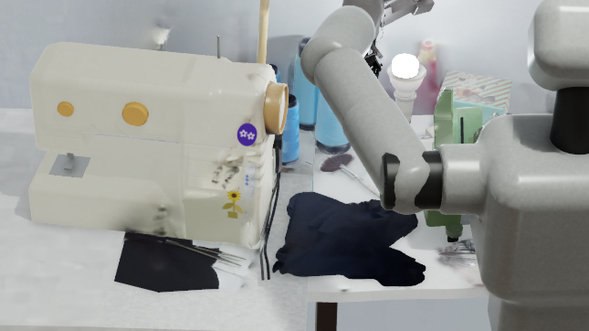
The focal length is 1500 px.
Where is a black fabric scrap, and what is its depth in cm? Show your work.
Pixel: (172, 270)
Edges: (117, 264), (214, 264)
Apparent span = 214 - 117 = 97 px
Actual span: about 16.4 cm
Depth = focal length * actual span / apparent span = 1500 * 16.4 / 97 = 253.6 cm
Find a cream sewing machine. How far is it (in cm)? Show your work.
Pixel: (235, 165)
Edges: (32, 117), (282, 147)
Apparent span = sqrt((282 - 32)^2 + (147 - 117)^2) = 252 px
Actual span: about 43.9 cm
Depth = focal length * actual span / apparent span = 1500 * 43.9 / 252 = 261.3 cm
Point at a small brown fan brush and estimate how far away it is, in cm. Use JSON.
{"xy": [341, 159], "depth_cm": 285.0}
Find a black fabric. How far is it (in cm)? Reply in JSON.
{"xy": [334, 242], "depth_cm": 263.8}
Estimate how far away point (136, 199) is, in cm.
260.7
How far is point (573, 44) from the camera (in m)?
2.00
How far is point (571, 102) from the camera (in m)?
2.08
